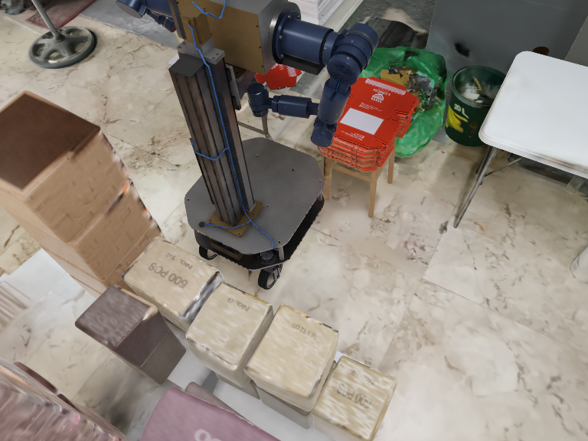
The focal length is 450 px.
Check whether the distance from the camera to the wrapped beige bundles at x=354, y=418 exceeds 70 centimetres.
Yep.
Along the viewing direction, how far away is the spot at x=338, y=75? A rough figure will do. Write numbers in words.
One hundred twenty-six centimetres.
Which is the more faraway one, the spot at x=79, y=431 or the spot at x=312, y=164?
The spot at x=312, y=164.
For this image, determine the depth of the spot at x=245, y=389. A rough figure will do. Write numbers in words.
One hundred eighty-four centimetres.
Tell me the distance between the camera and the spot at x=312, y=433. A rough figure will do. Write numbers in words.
One hundred eighty-two centimetres.
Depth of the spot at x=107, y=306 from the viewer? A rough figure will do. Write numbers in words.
One hundred sixty centimetres.
